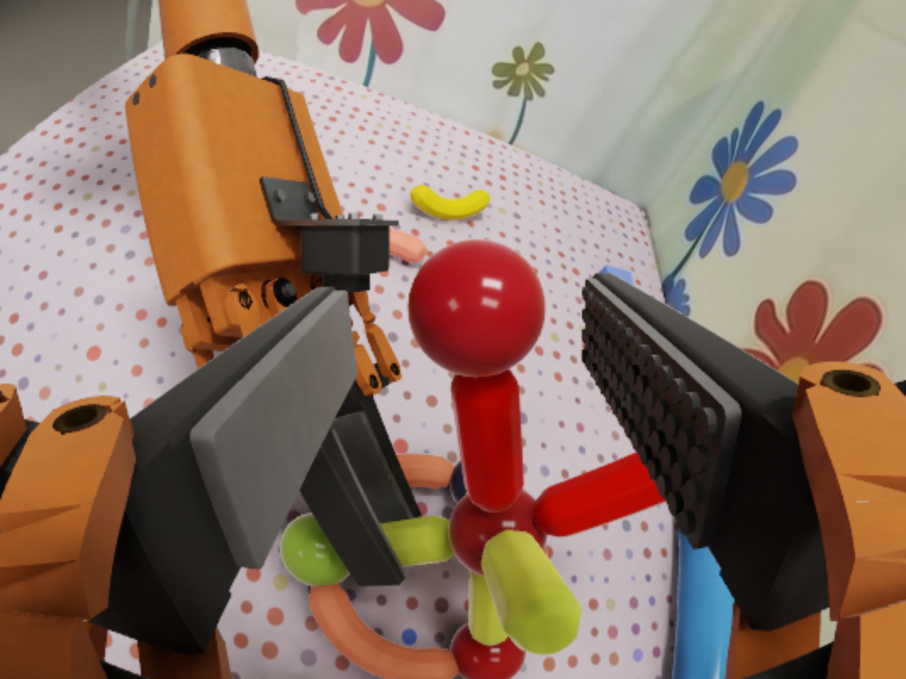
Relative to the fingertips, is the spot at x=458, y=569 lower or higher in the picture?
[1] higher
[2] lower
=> [2]
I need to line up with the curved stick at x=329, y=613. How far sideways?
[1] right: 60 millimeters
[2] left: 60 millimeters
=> [2]
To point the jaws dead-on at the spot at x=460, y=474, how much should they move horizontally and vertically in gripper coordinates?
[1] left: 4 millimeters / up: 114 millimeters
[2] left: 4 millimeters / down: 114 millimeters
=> [2]
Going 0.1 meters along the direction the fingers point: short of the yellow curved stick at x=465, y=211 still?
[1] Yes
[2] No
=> [1]
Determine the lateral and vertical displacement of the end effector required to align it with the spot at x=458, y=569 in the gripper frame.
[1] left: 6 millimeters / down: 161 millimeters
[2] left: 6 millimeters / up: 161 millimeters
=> [1]
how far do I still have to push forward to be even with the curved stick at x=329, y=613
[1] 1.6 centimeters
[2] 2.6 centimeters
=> [2]
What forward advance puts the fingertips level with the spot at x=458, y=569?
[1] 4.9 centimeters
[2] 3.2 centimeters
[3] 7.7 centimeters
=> [3]
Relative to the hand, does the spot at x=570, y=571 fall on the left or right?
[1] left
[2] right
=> [2]
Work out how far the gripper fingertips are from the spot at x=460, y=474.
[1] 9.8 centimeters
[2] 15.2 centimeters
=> [2]
